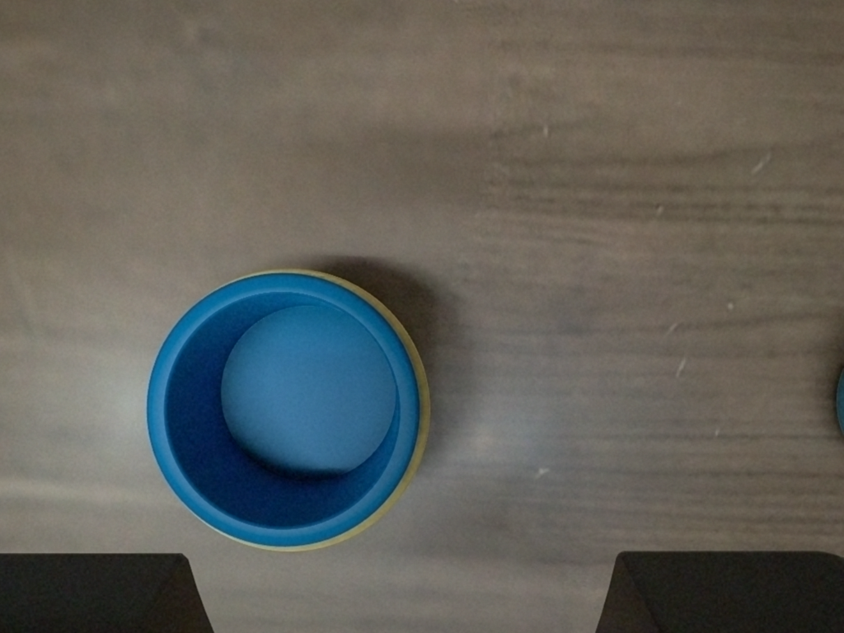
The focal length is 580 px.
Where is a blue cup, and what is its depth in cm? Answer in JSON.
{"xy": [313, 383], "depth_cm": 21.0}
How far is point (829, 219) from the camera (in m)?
0.22
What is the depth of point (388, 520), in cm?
22.2
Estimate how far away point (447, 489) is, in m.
0.22
